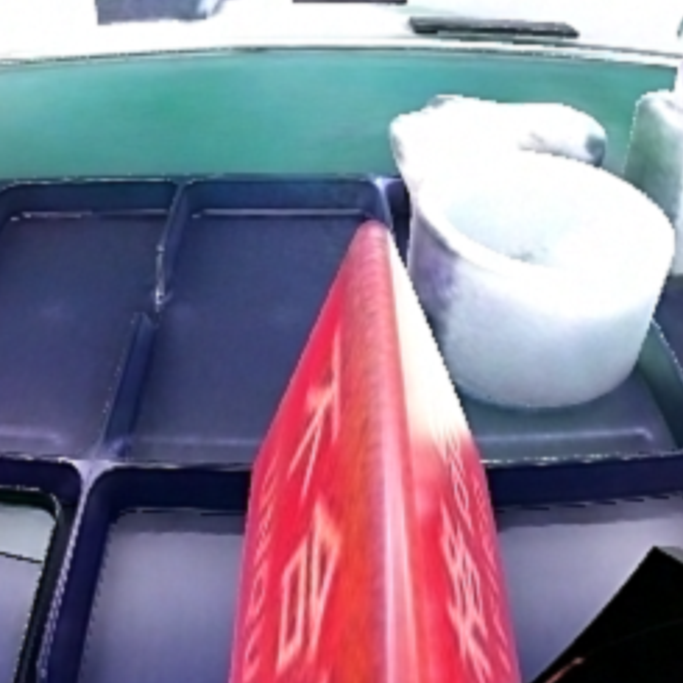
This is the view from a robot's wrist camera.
depth to the point at (x=34, y=349): 0.248 m
the white tape roll at pixel (x=542, y=299) camera range: 0.203 m
the point at (x=383, y=280) depth (from camera): 0.110 m
the point at (x=597, y=157)/the point at (x=338, y=338) farther from lens: the point at (x=597, y=157)
the point at (x=1, y=291) depth estimate: 0.276 m
the point at (x=221, y=249) camera range: 0.304 m
the point at (x=514, y=383) depth estimate: 0.226 m
